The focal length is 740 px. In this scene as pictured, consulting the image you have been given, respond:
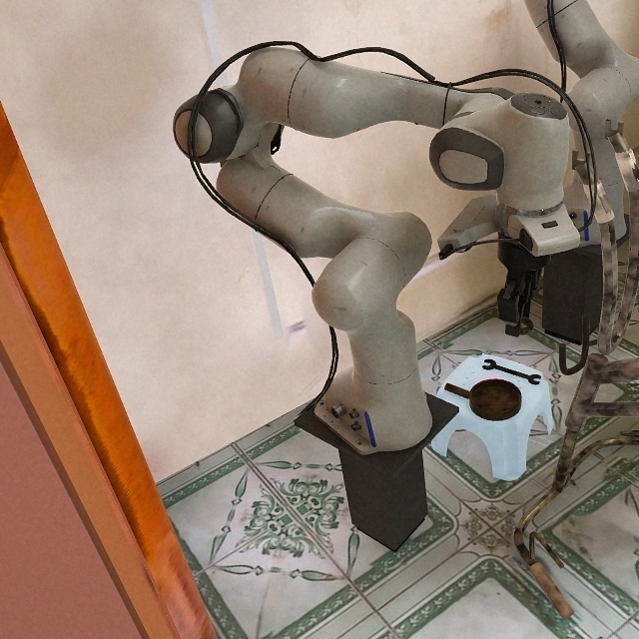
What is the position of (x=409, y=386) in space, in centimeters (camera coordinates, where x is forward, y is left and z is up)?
(125.3, -15.2, -11.3)

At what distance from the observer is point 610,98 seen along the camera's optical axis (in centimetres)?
151.0

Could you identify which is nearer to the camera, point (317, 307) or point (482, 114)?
point (482, 114)

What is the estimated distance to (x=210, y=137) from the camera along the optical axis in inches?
43.13

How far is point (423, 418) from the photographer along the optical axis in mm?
1309

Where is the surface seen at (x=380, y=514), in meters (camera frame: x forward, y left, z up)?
(1.453, -0.120, -0.381)

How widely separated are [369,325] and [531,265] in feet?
0.817

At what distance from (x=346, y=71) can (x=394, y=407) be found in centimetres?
54.9

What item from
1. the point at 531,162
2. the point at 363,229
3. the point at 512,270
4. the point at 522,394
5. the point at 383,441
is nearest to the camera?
the point at 531,162

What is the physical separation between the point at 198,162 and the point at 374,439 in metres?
0.554

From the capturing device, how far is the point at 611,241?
3.632ft

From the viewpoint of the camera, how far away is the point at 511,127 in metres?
0.929

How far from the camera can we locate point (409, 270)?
3.762 feet

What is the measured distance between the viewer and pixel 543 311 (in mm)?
1954

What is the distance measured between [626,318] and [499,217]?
1.344 feet

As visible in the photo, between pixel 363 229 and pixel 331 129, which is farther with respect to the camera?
pixel 363 229

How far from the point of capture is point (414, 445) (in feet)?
4.279
